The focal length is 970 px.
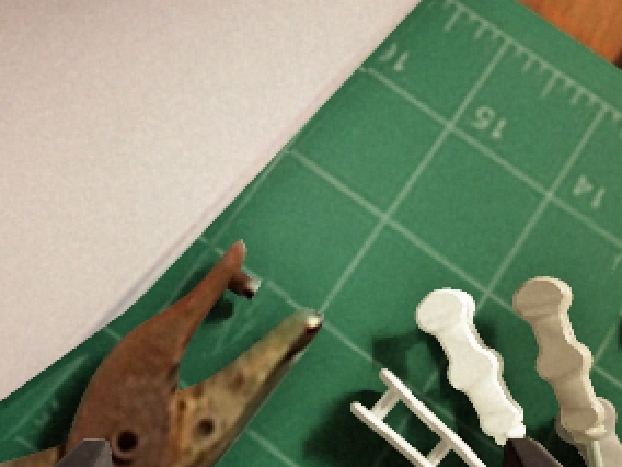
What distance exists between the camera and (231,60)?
7.84 inches

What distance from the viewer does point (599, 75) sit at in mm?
213

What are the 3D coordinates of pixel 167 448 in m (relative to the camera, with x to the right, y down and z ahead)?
(-0.026, 0.038, 0.174)

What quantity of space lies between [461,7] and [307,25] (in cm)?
3.6

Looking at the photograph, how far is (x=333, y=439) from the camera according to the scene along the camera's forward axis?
0.614 ft

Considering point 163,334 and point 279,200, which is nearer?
point 163,334

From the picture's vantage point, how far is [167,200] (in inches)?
7.47

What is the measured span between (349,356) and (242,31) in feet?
0.231

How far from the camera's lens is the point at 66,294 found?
0.183m

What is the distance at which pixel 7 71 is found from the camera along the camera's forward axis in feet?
0.639

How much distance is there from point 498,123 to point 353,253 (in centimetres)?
4.3

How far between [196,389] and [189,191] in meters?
0.039

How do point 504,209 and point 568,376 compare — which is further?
point 504,209

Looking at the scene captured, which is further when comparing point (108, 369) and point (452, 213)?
point (452, 213)

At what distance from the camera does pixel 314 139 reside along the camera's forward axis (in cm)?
20.2

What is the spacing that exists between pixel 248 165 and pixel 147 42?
0.112 ft

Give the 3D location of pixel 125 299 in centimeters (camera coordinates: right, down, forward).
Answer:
(-3.5, 1.2, 18.4)

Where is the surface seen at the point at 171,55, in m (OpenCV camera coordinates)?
(-0.029, -0.037, 0.198)

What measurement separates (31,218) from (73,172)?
0.039 feet

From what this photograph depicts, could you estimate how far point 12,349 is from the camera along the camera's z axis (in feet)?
0.588

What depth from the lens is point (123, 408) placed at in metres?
0.173
